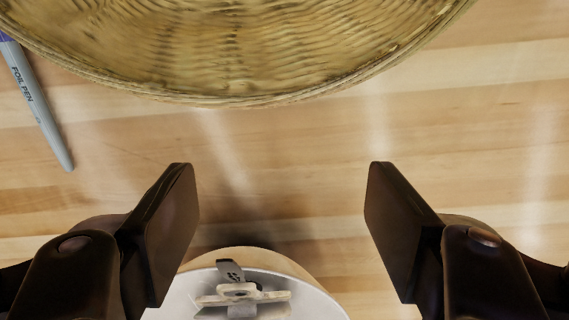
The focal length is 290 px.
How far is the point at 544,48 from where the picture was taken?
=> 18.9 cm
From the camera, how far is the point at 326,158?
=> 23.0 cm
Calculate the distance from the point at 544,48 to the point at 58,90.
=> 32.4 cm
